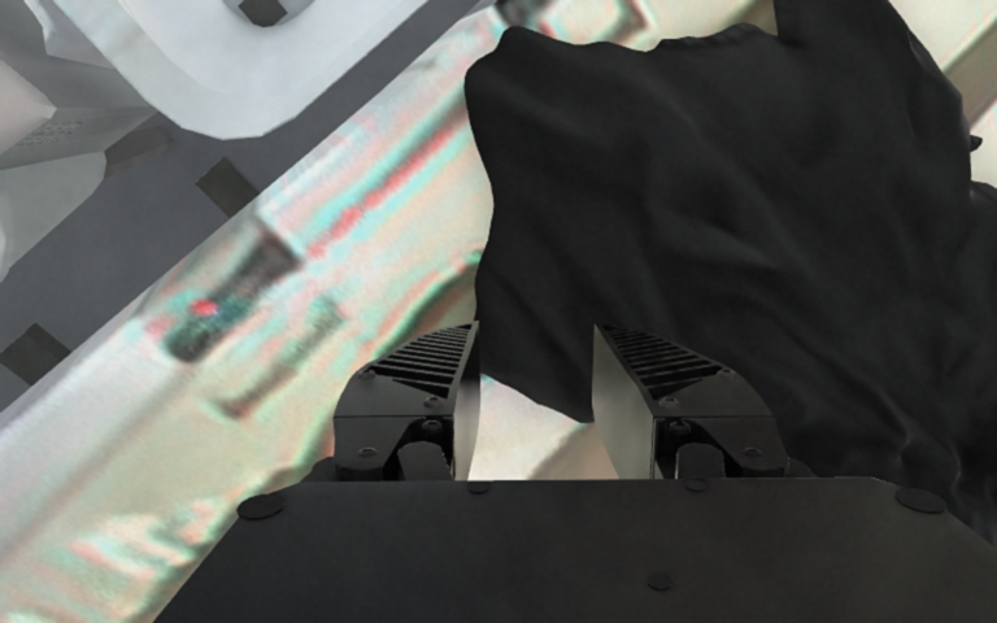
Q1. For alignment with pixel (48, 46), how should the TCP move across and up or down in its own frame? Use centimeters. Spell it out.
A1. eighteen centimetres to the left and nine centimetres up

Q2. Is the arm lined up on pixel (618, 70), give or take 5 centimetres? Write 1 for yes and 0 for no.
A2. 0

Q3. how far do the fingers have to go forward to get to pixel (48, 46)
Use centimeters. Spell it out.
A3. ten centimetres

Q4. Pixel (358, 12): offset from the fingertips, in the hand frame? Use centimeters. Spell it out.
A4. seven centimetres to the left, eleven centimetres up and sixteen centimetres forward

